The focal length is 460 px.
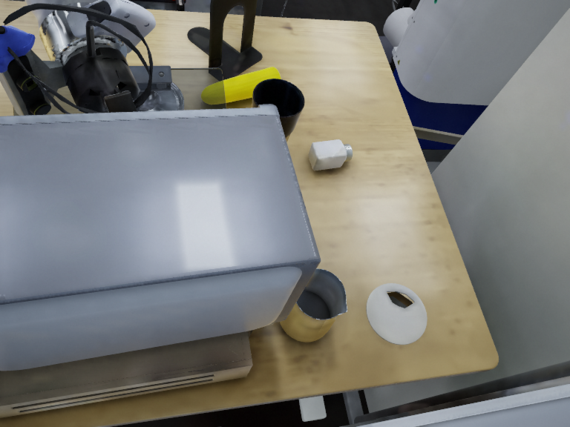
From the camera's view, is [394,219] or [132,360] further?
[394,219]

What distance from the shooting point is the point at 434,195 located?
0.793 m

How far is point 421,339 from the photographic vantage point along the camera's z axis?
65.2cm

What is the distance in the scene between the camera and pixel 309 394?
0.586 m

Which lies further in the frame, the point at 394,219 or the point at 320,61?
the point at 320,61

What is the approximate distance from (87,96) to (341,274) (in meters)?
0.416

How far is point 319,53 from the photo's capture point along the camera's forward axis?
0.931 m

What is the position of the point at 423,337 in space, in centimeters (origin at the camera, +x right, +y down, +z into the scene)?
(19.8, 17.8, 65.4)

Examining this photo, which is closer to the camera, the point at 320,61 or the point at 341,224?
the point at 341,224

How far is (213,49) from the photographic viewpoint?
0.807 meters

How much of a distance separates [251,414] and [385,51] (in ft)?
4.485

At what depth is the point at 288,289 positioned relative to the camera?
43.0cm

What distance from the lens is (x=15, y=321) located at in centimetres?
35.2

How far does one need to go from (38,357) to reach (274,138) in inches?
12.29

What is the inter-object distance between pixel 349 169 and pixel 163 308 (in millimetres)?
475

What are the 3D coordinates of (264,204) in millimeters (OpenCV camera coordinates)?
(-19, -9, 428)

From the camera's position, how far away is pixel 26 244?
1.193ft
